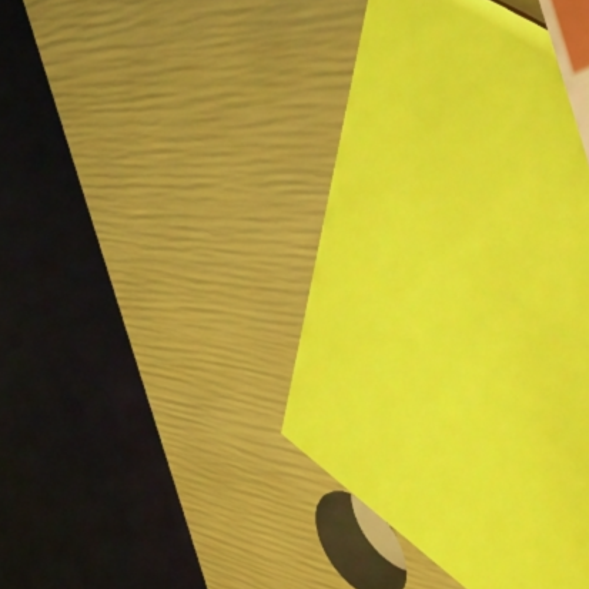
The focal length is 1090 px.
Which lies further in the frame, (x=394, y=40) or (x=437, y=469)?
(x=437, y=469)

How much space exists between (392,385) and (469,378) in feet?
0.10

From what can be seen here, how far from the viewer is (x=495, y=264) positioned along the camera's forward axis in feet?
0.91

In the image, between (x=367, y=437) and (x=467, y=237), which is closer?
(x=467, y=237)

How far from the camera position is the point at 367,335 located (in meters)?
0.32

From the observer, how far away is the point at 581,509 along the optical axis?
0.29 meters

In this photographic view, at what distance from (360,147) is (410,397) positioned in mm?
75

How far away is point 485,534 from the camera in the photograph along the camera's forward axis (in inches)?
12.47

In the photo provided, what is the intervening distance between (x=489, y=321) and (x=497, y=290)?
10 mm

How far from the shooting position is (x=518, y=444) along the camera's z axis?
0.964 ft

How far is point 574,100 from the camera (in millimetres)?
192

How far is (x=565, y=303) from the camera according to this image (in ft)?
0.87

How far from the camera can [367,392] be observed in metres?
0.33

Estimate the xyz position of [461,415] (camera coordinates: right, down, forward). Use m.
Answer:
(0.047, 0.034, 0.306)

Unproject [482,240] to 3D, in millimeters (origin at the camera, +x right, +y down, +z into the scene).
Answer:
(48, -14, 277)

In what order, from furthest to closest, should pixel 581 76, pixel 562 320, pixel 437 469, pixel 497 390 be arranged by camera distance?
pixel 437 469 > pixel 497 390 > pixel 562 320 > pixel 581 76

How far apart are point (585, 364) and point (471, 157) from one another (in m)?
0.06

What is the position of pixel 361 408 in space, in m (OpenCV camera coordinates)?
(0.021, 0.035, 0.337)

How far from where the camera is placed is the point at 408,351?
1.023ft

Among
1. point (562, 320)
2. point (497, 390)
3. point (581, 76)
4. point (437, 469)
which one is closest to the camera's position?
point (581, 76)

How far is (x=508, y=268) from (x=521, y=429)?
0.153 ft

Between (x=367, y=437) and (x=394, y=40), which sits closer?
(x=394, y=40)

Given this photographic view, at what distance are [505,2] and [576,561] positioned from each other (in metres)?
0.15
